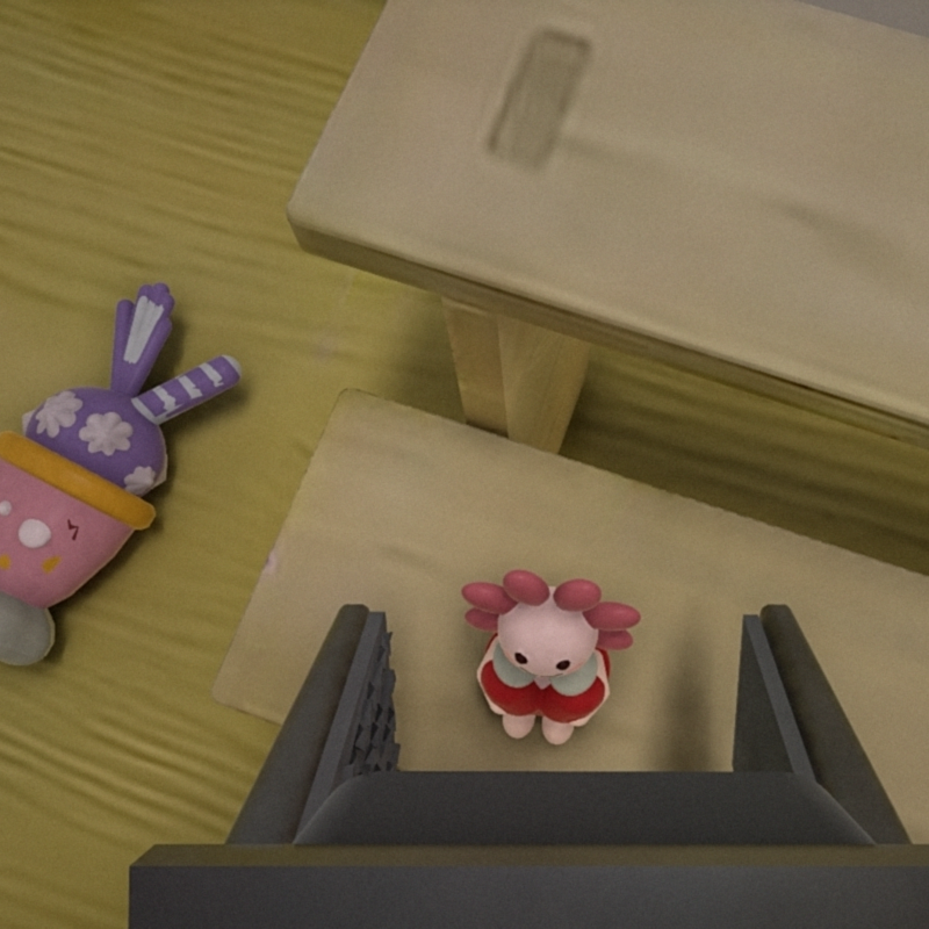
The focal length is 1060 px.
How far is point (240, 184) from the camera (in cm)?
34.2
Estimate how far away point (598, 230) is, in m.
0.15
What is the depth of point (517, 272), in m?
0.15
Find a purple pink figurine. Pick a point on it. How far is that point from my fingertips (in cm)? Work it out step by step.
Where the fingertips would meet: at (564, 687), depth ≈ 14.5 cm
Purple pink figurine: at (96, 447), depth ≈ 27.7 cm
Ahead = object depth − fingertip depth = 27.7 − 14.5 = 13.2 cm
Right of the fingertips ≈ -12.1 cm
Down from the fingertips ≈ -3.5 cm
Distance = √(ahead² + right² + down²) = √(13.2² + (-12.1)² + (-3.5)²) = 18.2 cm
